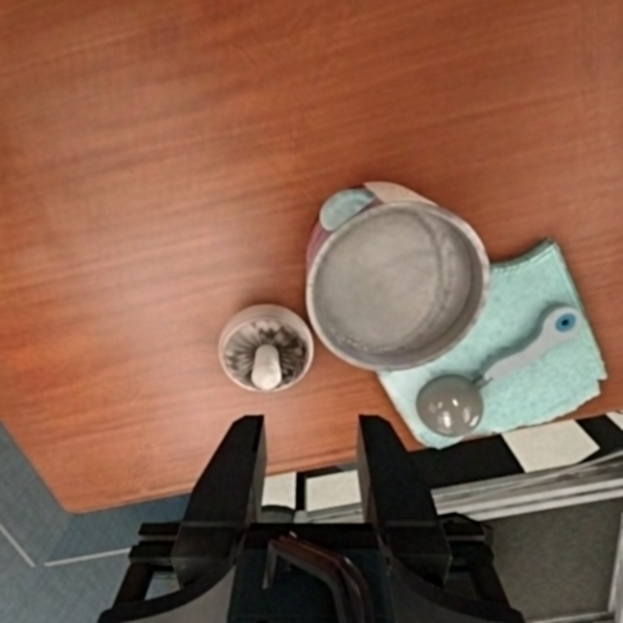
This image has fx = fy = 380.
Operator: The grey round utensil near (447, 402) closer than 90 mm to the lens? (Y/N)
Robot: N
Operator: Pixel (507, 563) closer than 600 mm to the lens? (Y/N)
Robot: Y
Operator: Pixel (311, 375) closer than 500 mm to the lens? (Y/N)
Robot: Y
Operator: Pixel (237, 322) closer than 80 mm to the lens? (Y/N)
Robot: N
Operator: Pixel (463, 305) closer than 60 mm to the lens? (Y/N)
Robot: N
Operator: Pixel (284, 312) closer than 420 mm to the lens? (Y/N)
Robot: Y
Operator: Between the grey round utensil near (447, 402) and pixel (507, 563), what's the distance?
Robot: ~275 mm
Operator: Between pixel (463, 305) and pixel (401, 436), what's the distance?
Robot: ~121 mm
